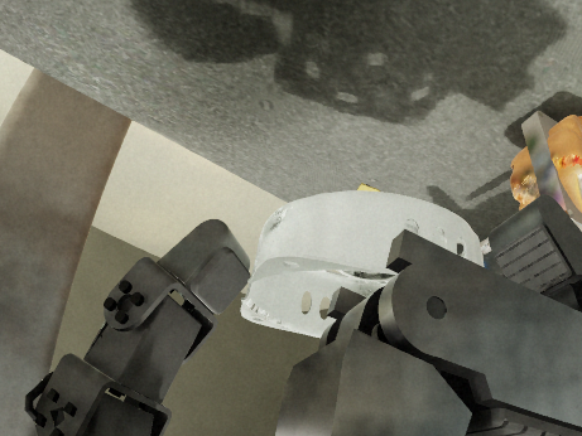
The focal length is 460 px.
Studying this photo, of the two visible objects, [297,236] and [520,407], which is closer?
[520,407]

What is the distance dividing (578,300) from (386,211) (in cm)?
6.5

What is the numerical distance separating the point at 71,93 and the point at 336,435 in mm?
520

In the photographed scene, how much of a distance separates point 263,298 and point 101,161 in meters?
0.39

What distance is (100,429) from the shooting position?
11.2 cm

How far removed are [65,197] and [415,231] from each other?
413 millimetres

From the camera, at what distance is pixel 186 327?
14.3cm

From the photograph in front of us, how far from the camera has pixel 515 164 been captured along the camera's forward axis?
8.31 inches

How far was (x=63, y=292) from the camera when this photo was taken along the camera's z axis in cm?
42.3

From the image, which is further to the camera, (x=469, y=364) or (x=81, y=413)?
(x=81, y=413)

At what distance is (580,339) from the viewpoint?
0.187ft

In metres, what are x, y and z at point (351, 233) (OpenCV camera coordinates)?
(0.016, 0.004, 0.118)

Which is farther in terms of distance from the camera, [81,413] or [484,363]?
[81,413]

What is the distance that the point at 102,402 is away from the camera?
116mm

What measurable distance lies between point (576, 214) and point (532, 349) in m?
0.15

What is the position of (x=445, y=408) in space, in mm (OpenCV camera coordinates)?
(17, 22, 47)

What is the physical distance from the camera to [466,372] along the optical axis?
5.1 centimetres

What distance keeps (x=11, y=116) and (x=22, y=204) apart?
95mm

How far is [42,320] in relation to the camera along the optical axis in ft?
1.31

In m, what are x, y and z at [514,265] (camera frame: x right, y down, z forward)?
(0.066, 0.015, 0.124)

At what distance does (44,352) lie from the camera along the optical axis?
1.290 feet
